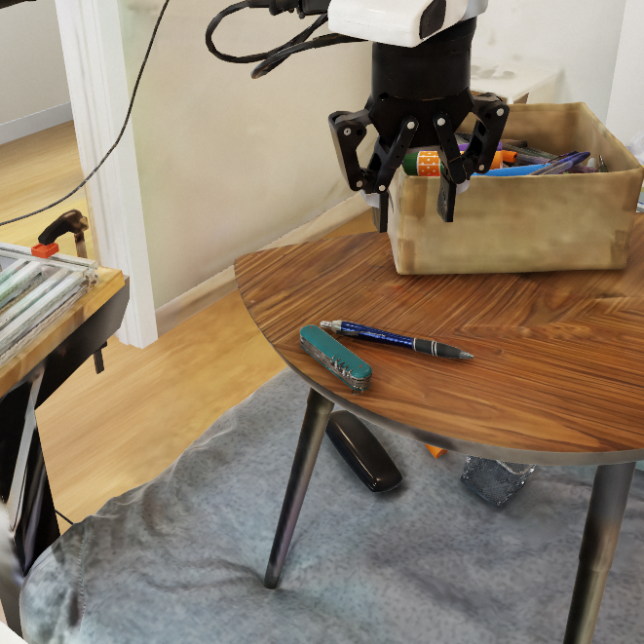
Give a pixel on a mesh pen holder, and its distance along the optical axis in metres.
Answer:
[484, 482], 1.288 metres

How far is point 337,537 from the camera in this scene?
1.214 metres

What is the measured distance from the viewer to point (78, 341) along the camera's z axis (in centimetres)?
129.2

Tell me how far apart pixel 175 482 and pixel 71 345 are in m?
0.261

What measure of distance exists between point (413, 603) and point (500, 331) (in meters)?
0.485

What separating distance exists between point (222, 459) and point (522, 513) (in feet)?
1.519

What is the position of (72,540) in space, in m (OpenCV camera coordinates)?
(-0.362, 0.316, 1.249)

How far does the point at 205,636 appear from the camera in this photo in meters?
1.091

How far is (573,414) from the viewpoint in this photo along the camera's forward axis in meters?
0.690

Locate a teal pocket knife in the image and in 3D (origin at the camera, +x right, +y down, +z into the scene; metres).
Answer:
(346, 361), at (0.020, 0.033, 0.721)

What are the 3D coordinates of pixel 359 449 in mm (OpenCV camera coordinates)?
(57, 192, 1308)

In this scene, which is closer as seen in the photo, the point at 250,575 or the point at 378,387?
the point at 378,387

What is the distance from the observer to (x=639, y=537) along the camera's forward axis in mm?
1203

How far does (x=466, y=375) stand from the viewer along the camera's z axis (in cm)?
73.4

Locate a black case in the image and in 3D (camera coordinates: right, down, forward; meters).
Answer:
(341, 429), at (0.030, 0.165, 1.333)

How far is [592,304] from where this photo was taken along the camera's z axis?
2.723ft

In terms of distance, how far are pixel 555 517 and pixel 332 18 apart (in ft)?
2.953

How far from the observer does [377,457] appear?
51.40 inches

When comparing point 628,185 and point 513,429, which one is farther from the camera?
point 628,185

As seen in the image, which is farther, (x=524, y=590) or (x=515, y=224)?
(x=524, y=590)
